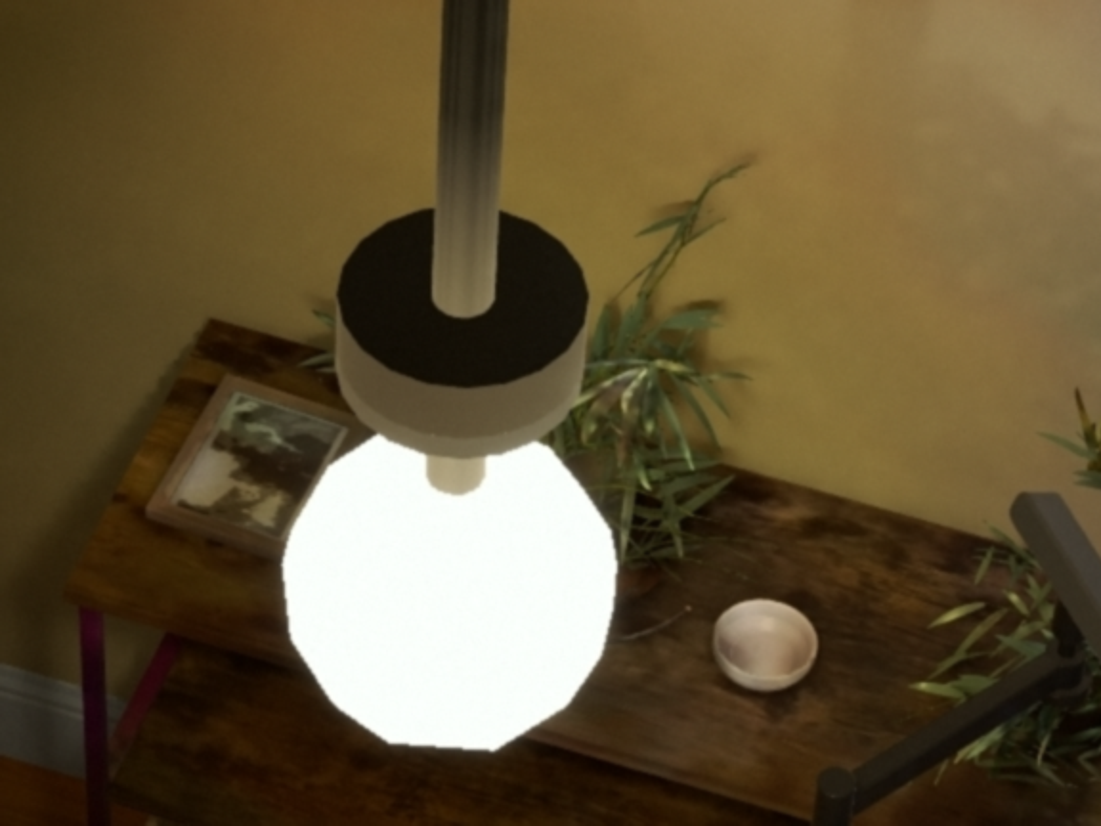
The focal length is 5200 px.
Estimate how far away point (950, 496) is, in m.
4.691
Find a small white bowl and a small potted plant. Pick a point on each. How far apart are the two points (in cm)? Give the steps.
Small white bowl: at (754, 639), depth ≈ 457.4 cm
Small potted plant: at (614, 469), depth ≈ 458.4 cm
Gap across the image ≈ 19.4 cm
Depth gap = 458.4 − 457.4 = 1.0 cm
Total distance = √(gap across the image² + depth gap²) = √(19.4² + 1.0²) = 19.4 cm
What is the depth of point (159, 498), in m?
4.624
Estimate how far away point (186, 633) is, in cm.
455.5
